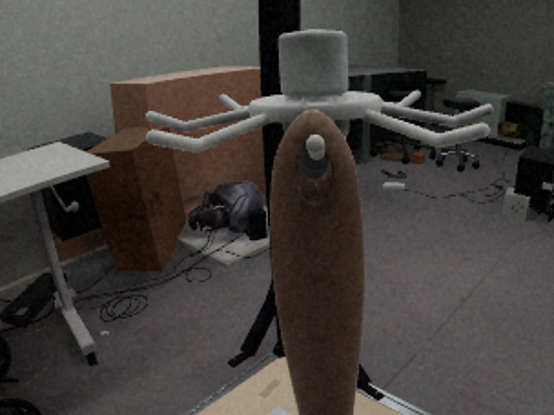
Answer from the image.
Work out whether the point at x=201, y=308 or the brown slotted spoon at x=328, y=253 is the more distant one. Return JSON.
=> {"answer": "point at x=201, y=308"}
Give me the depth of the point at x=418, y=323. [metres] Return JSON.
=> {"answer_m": 1.714}
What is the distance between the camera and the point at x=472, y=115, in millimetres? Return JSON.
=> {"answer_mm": 129}
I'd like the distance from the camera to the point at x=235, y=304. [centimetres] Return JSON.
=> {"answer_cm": 193.3}
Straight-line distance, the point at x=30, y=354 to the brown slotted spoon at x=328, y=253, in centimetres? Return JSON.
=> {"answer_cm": 197.4}
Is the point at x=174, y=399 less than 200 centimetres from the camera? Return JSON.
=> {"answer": true}
